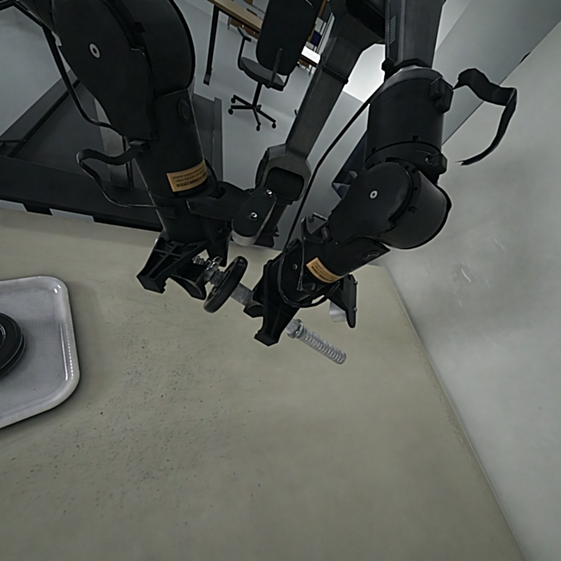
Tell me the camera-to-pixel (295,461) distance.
13.9 inches
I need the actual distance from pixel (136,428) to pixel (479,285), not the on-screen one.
28.5 inches
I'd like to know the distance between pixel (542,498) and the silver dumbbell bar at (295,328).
21.9 inches
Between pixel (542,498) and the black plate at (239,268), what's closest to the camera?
the black plate at (239,268)
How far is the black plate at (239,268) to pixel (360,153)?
73.3 inches
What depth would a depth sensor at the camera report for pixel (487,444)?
18.9 inches
